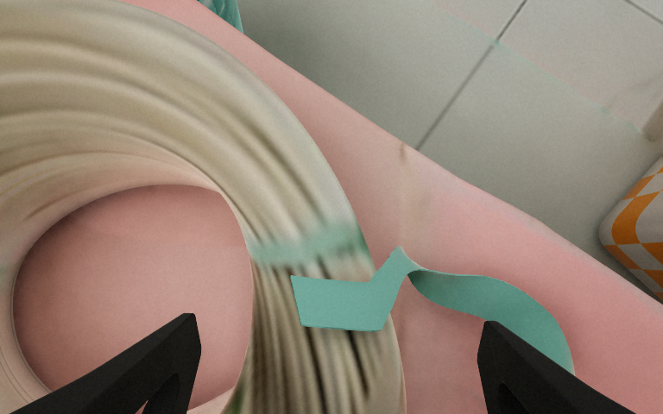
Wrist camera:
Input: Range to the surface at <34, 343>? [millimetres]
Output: 161mm.
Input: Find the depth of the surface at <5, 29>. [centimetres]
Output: 9.9cm.
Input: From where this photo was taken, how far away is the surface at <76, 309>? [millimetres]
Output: 162mm.
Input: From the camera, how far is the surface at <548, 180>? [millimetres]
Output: 471mm.
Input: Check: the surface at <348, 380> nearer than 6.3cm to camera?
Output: No.
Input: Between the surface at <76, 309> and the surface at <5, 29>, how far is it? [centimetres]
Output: 10.7cm.
